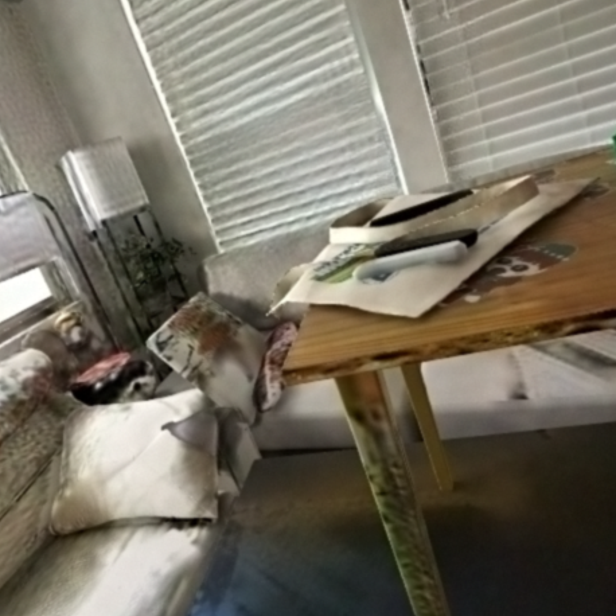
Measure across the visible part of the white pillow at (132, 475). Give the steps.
Actual size ≈ 32.5 cm
Edge pixels: (126, 403), (136, 516)
Size in the image = √((136 − 126)² + (516 − 403)²) = 113 px
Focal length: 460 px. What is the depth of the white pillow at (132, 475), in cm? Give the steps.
Distance = focal length × actual size / size in the image = 460 × 32.5 / 113 = 132.3 cm
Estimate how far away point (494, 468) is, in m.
0.87
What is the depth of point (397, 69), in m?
1.61
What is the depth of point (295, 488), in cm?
100.6
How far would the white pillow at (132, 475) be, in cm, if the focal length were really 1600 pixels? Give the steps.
Distance = focal length × actual size / size in the image = 1600 × 32.5 / 113 = 460.2 cm
